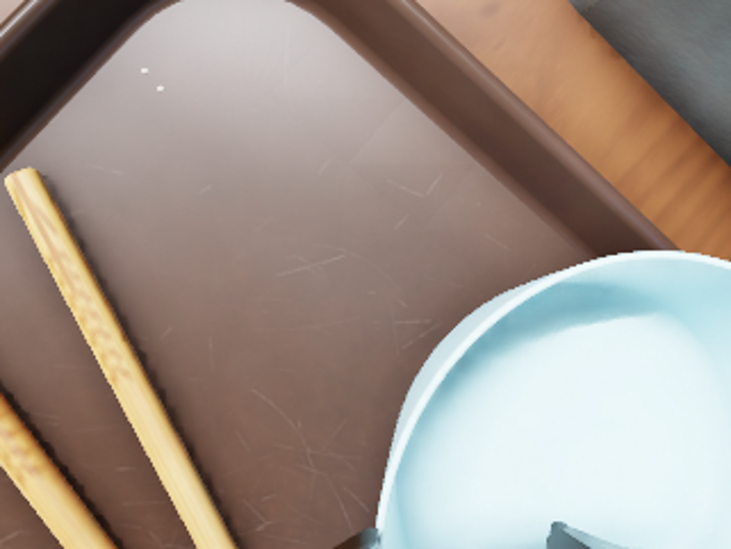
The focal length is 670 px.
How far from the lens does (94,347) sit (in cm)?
16.3

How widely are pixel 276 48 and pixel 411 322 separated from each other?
0.078 meters

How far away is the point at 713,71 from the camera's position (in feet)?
0.525

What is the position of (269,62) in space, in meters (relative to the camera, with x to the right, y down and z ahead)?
(-0.023, -0.054, 0.168)

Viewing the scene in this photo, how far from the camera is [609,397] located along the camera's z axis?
0.185m

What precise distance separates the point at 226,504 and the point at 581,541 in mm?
108

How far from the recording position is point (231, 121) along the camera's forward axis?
169mm

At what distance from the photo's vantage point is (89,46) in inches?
6.30

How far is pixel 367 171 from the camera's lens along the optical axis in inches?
6.86

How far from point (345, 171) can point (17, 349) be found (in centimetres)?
8.7

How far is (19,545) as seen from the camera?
17.3 centimetres

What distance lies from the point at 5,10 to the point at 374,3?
3.41 inches

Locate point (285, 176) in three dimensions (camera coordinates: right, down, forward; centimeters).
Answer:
(-1.9, -2.6, 17.2)

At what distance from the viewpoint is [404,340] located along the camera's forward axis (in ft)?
0.590

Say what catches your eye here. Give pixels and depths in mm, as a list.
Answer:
- wooden chopstick (76, 292): 161 mm
